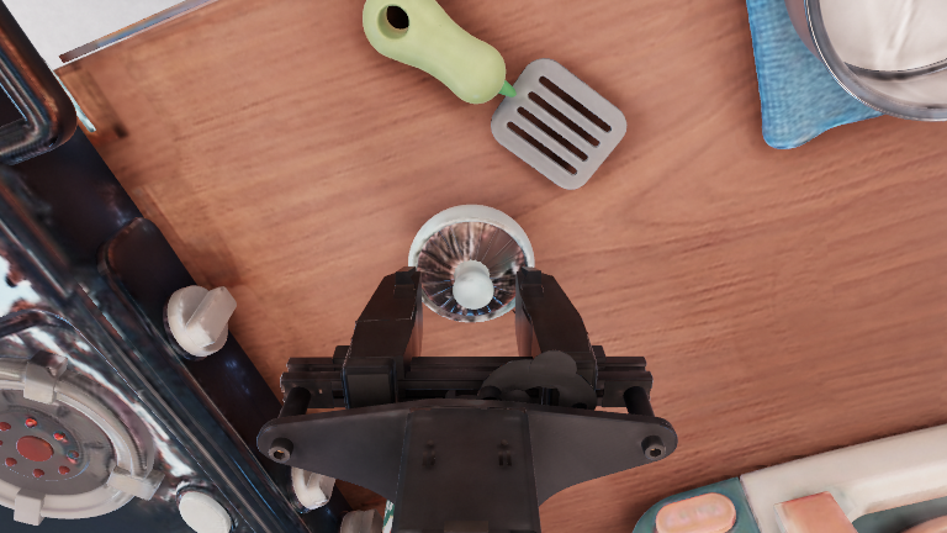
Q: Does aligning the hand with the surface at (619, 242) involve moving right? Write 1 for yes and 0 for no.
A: 1
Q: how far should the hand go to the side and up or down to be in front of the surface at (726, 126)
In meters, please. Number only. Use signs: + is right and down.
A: [+0.090, -0.050]
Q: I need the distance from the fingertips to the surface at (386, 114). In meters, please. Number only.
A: 0.070
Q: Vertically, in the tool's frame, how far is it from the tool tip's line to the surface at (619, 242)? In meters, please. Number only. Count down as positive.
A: -0.004
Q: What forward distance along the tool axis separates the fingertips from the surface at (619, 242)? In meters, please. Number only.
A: 0.035
